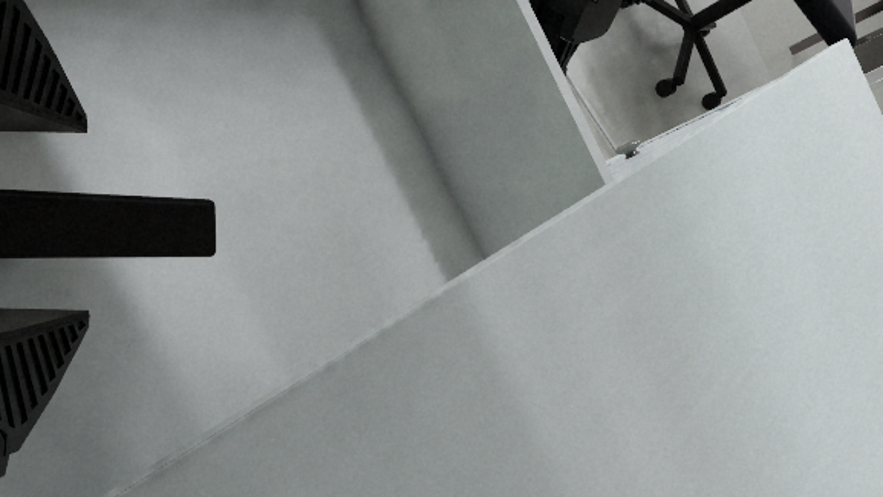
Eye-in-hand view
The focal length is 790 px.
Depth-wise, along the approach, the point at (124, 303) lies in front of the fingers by 158 mm.
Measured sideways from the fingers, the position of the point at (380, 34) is 75 mm right.
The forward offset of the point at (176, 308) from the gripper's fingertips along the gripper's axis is 175 mm.
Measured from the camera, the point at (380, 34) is 522 mm away.
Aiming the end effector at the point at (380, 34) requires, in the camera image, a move up.
